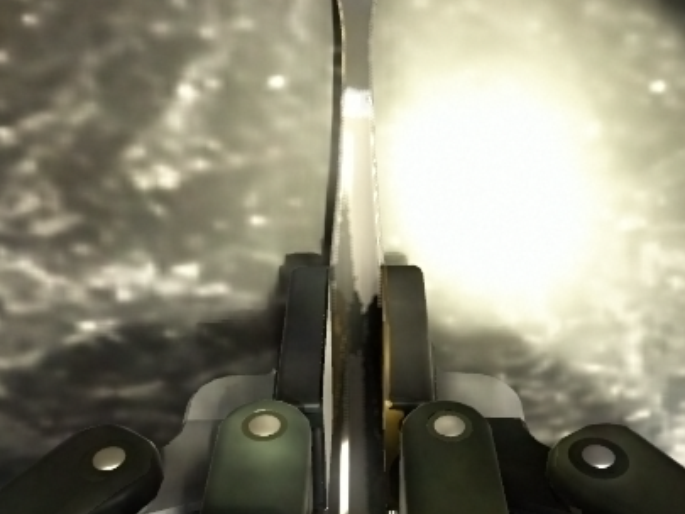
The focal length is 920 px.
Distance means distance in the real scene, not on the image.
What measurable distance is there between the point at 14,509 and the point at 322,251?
78 mm

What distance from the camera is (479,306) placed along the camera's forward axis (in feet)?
0.565

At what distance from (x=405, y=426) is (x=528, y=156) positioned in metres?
0.069

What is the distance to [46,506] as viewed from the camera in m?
0.108

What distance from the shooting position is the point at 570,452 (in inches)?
4.48

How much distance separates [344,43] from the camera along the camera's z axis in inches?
6.11

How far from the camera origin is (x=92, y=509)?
10.8 cm

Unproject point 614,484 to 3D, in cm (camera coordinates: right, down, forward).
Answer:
(3.2, 2.7, 10.9)

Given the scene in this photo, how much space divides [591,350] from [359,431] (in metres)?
0.047

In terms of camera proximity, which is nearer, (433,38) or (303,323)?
(303,323)

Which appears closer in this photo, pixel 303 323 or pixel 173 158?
pixel 303 323

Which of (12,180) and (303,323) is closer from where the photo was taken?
(303,323)

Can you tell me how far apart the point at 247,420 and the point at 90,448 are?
0.064 feet

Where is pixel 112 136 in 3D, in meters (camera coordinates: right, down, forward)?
(-0.042, -0.022, 0.169)

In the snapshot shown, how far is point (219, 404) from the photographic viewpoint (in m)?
0.131

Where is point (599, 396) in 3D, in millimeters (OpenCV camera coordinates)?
(49, 26, 174)

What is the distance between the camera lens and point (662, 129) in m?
0.168

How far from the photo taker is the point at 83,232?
17.2cm

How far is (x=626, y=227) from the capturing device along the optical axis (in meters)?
0.170
